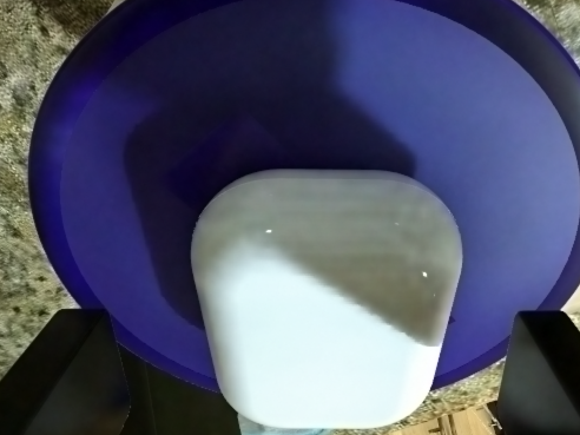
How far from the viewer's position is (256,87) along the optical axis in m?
0.072

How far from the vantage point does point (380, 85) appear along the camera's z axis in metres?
0.070

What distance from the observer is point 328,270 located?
0.066 metres

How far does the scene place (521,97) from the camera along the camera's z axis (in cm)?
6.9

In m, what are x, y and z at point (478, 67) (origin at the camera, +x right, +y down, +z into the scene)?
(0.029, -0.023, 0.067)

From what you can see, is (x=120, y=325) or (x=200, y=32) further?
(x=120, y=325)

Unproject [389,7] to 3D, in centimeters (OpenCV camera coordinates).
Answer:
(1.4, -3.0, 6.3)

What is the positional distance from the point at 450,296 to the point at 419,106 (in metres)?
0.031

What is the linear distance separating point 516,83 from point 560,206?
2.8 cm

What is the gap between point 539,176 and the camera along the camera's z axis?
7.8cm

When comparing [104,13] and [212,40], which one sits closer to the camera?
[212,40]

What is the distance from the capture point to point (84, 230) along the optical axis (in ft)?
0.305

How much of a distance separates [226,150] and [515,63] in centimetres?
4.9

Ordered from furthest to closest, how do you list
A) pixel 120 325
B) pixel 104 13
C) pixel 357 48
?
pixel 104 13
pixel 120 325
pixel 357 48

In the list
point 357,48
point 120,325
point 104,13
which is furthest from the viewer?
point 104,13

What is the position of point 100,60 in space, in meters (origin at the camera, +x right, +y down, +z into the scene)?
(-0.028, -0.024, 0.071)

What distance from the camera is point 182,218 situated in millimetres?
90

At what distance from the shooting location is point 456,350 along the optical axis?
109mm

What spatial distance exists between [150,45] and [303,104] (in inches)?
0.96

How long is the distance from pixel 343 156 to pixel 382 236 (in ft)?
0.068

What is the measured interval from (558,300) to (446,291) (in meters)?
0.045

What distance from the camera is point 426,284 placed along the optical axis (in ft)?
0.219

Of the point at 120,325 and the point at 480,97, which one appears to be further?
the point at 120,325
